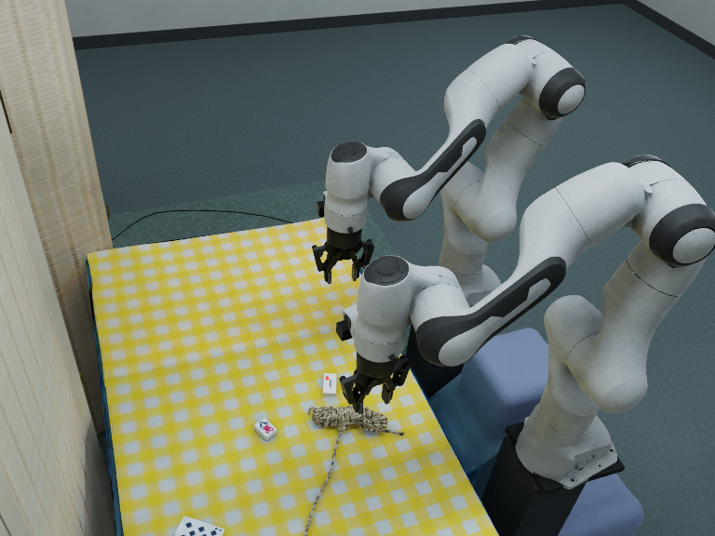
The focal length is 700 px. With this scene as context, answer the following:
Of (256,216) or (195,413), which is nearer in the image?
(195,413)

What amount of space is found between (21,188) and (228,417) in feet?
2.22

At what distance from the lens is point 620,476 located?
2398 millimetres

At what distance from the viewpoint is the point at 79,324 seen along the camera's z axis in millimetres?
2032

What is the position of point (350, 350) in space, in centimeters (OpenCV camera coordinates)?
(-1.7, 20.4, 173.9)

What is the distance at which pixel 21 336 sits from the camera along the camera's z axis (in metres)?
1.08

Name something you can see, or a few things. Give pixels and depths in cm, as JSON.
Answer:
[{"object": "rope coil", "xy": [374, 422], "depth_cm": 153.6}]

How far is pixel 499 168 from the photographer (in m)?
1.58

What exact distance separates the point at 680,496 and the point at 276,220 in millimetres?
2010

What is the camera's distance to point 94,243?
1922mm

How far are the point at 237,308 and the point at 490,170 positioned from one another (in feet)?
2.39

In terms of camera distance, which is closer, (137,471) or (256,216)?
(137,471)

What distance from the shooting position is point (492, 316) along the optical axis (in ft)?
3.51

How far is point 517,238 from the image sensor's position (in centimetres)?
335.2

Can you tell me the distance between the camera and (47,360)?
124.0 cm

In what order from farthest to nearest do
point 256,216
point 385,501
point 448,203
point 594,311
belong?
1. point 256,216
2. point 448,203
3. point 385,501
4. point 594,311

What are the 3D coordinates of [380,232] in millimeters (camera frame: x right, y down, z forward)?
(107, -169, 3306)

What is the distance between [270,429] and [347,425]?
170 mm
